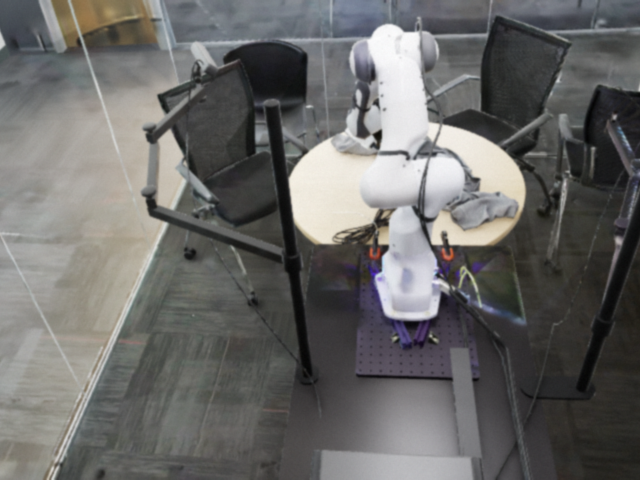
Figure out the depth difference between the chair seen at <505, 118> and the closer black coiled cable seen at <376, 221>
Roughly is fine. Roughly 1.1 metres.
Figure out the depth difference between the point at <196, 306> and the closer point at <487, 281>
Roughly is fine. Roughly 1.3 metres.
Figure out the depth difference between the point at <550, 285> and the closer point at <509, 274>
Roughly is fine. Roughly 1.2 metres.
